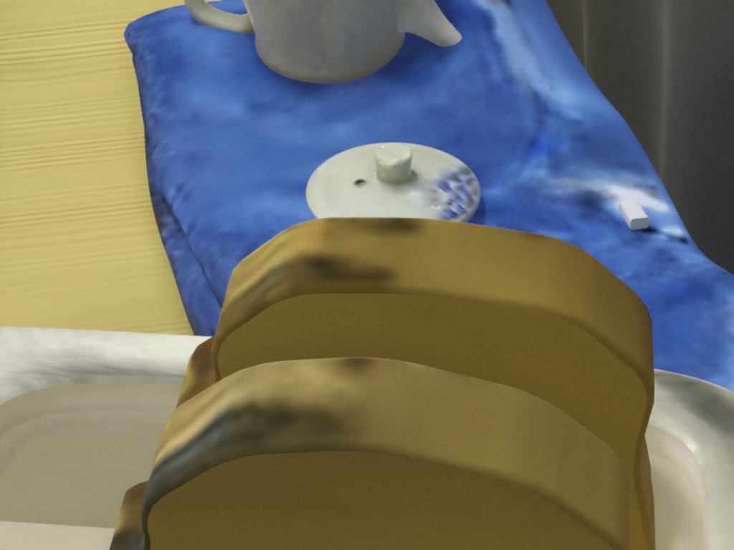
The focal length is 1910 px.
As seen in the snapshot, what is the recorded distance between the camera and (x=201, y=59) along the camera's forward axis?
0.80 meters

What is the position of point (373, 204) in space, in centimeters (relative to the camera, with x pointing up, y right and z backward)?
(2.5, 0.2, -67.3)

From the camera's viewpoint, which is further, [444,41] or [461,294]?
[444,41]

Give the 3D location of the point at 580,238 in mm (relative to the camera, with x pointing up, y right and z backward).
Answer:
(13, 76, -682)

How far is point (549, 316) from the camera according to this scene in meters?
0.35

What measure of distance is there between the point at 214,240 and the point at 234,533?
0.36 meters

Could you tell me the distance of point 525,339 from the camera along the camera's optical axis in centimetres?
35.9

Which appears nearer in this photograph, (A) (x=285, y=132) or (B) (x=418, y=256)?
(B) (x=418, y=256)

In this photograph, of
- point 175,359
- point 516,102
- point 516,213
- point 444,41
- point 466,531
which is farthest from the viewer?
point 444,41

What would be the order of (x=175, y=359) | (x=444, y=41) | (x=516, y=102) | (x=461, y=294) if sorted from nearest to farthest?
(x=461, y=294)
(x=175, y=359)
(x=516, y=102)
(x=444, y=41)

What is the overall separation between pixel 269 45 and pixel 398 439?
47.8 cm

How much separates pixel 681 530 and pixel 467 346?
0.213 ft

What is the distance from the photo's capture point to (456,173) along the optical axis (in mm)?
691

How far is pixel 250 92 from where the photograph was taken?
784mm

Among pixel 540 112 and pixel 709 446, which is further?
pixel 540 112

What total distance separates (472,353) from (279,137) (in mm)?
404

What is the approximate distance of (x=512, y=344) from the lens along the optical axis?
360 millimetres

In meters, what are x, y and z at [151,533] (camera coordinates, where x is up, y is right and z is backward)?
(-0.046, -0.038, -0.338)

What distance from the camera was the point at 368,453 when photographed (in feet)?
1.05

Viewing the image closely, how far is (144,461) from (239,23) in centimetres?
41.2

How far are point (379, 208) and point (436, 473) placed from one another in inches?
13.93

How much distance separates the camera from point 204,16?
0.81 meters

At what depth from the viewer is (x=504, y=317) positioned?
356 mm
